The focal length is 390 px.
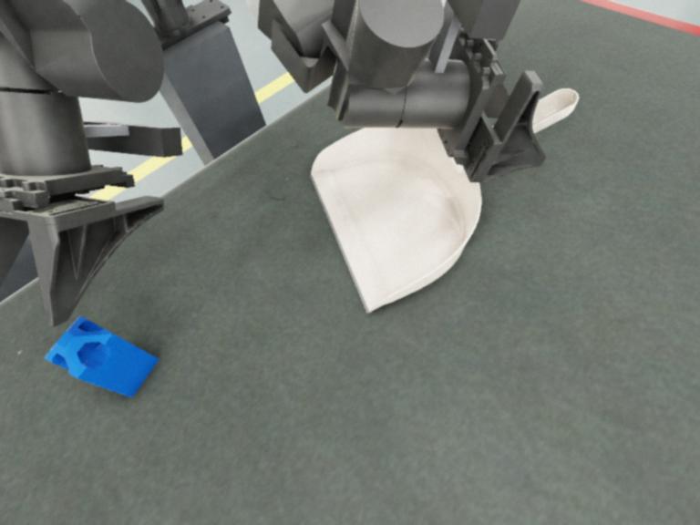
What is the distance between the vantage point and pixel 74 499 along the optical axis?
35.3 cm

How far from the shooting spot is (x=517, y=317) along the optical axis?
390mm

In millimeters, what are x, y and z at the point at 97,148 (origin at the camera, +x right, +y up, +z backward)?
(-236, 107, -362)

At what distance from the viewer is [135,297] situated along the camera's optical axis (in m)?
0.460

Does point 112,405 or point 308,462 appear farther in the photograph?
point 112,405

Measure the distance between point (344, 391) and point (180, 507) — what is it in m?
0.173

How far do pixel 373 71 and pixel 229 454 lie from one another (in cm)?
34.7

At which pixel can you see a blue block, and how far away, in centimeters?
(112, 371), 36.2 centimeters

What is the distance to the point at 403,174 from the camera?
19.93 inches

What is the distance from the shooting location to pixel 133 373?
1.271ft

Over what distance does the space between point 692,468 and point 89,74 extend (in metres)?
0.514

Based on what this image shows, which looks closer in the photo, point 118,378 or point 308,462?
point 308,462

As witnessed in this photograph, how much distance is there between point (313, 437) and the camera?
0.355m

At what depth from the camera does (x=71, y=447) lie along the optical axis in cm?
37.8

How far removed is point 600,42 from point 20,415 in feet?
2.978

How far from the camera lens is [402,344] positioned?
0.390 metres

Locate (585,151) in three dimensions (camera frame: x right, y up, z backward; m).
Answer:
(0.299, 0.141, -0.489)

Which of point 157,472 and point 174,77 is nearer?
point 157,472
